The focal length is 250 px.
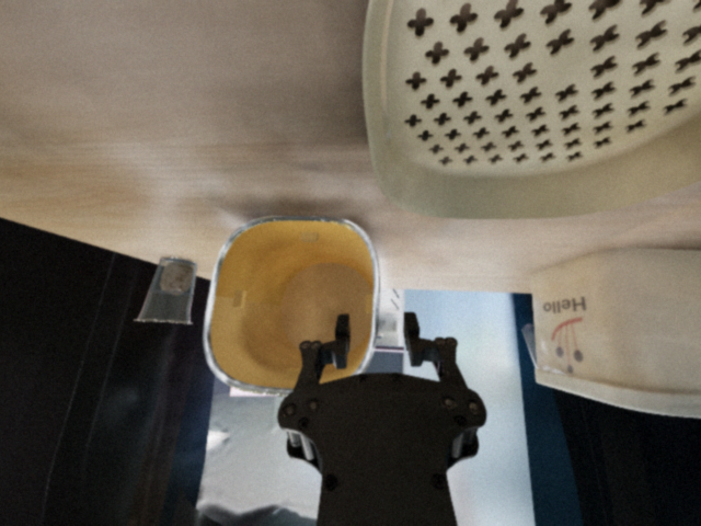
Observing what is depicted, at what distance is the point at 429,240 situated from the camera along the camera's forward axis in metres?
0.26

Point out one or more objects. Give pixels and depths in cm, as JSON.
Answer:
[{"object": "clear plastic cup", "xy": [169, 302], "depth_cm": 37.5}, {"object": "cream bin", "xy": [675, 279], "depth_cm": 22.3}]

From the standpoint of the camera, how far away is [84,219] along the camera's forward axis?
27.3 cm

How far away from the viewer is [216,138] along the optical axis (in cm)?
13.9

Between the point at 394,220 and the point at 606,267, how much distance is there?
224 millimetres

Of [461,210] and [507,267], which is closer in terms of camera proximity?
[461,210]

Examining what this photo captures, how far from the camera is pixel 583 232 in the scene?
0.699ft

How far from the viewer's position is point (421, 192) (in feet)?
0.46

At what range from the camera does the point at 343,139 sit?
0.13 m

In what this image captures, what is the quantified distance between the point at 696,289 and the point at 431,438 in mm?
320

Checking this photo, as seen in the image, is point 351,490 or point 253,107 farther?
point 253,107

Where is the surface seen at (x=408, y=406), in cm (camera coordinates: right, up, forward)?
(2.5, -6.2, 11.0)

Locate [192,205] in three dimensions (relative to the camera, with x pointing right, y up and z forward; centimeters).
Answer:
(-13.2, 4.9, 22.1)

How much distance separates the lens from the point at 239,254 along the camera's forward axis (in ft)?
0.80

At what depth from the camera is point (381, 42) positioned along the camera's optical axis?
0.07 m

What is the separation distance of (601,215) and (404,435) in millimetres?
216

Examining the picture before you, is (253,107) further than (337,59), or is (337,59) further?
(253,107)

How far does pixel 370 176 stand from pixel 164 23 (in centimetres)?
10.7
